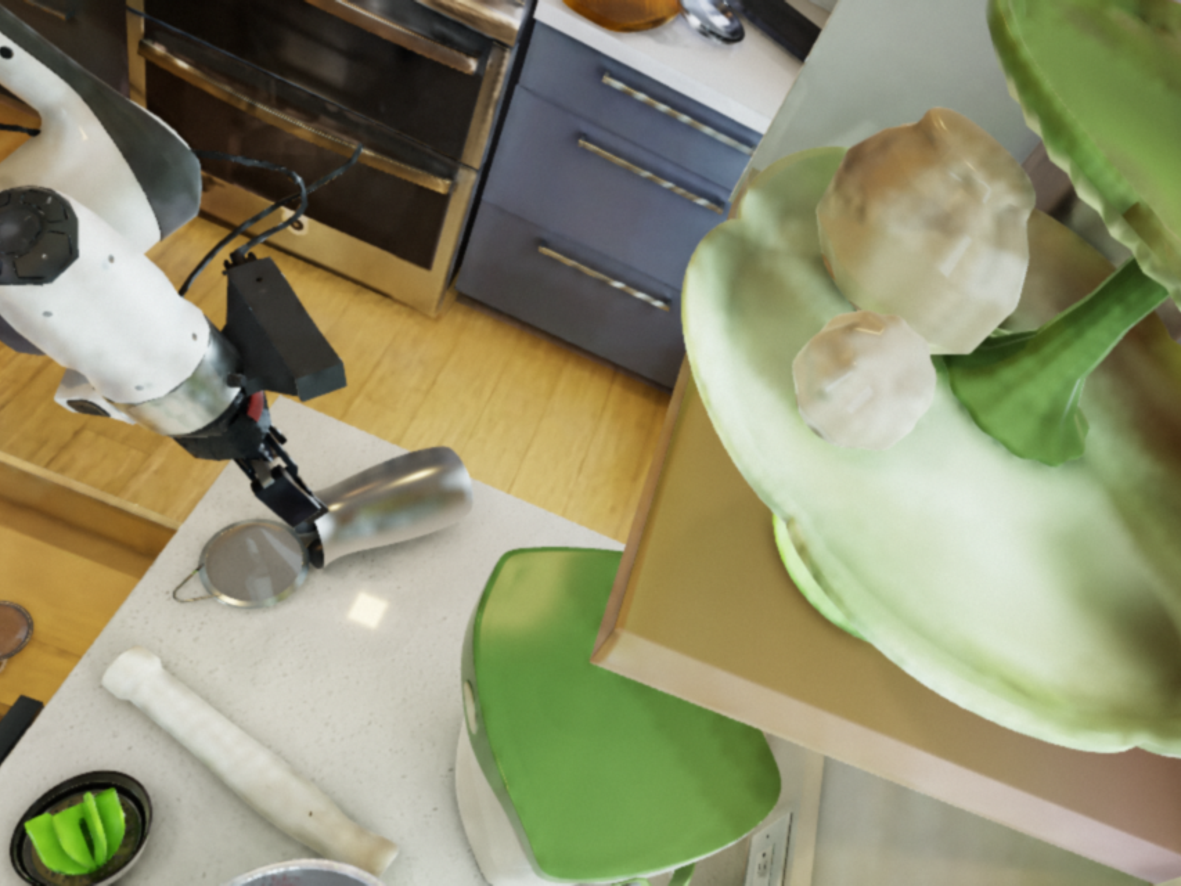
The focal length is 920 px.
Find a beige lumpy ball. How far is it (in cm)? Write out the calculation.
Position in the image: (914, 234)
Edge pixels: (837, 170), (1024, 279)
Size in pixels = √((1024 − 837)² + (279 − 170)²) = 216 px
Physical size ≈ 8.6 cm
Depth = focal length × physical size / size in pixels = 920 × 8.6 / 216 = 36.6 cm
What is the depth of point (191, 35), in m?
1.86
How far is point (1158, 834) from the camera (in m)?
0.44
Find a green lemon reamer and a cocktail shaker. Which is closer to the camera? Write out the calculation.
Green lemon reamer: pixel (68, 835), depth ≈ 65.6 cm
Cocktail shaker: pixel (422, 507), depth ≈ 91.2 cm
Compare the depths: 65.6 < 91.2
Closer: green lemon reamer
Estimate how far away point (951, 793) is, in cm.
43.8
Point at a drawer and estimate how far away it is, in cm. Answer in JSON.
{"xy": [583, 190], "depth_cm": 204.5}
